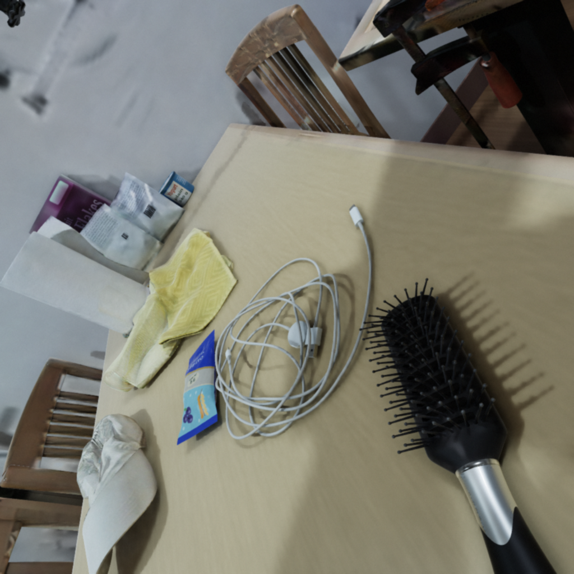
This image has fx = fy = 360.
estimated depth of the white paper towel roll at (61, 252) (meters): 0.80
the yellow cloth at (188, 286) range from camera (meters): 0.68
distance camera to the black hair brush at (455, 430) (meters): 0.19
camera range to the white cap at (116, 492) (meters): 0.43
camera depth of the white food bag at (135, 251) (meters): 1.08
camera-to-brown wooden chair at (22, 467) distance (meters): 0.82
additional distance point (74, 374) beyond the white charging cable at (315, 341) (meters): 0.86
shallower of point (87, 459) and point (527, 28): point (527, 28)
